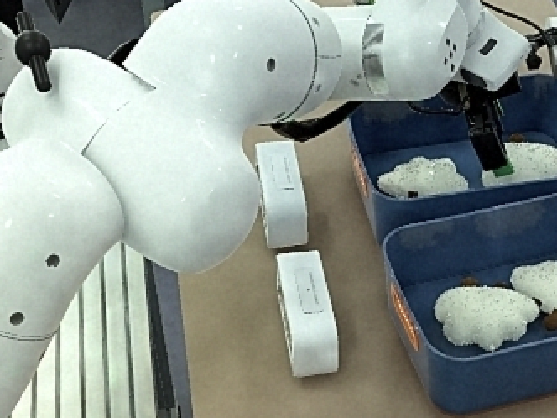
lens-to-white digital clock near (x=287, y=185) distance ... 1.38 m
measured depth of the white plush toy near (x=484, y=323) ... 1.23 m
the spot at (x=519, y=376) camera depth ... 1.17 m
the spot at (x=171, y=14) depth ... 0.89 m
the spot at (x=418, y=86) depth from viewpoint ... 1.15 m
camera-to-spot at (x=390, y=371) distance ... 1.25 m
